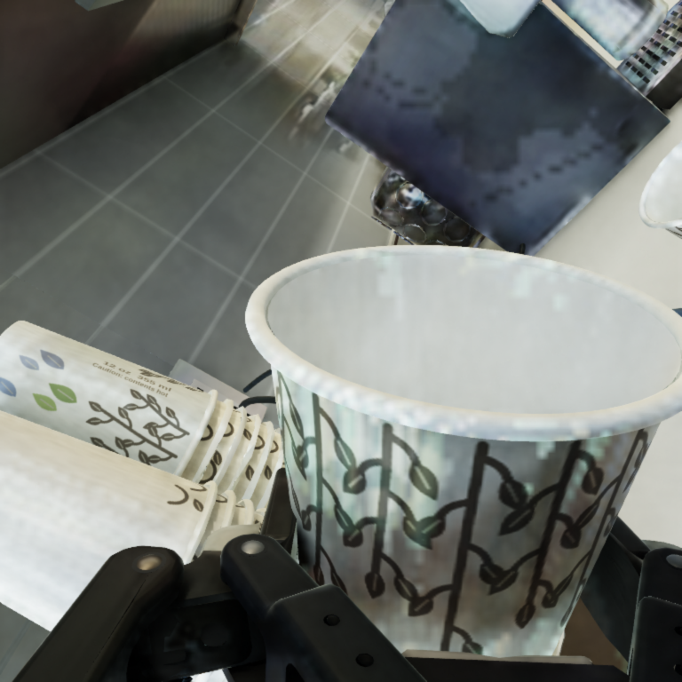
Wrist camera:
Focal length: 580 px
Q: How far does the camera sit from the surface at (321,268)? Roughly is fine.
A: 0.15 m.
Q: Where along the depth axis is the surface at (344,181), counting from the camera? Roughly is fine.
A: 1.22 m.
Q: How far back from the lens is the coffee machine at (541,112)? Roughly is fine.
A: 0.67 m.
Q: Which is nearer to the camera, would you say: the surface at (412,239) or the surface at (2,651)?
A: The surface at (2,651).
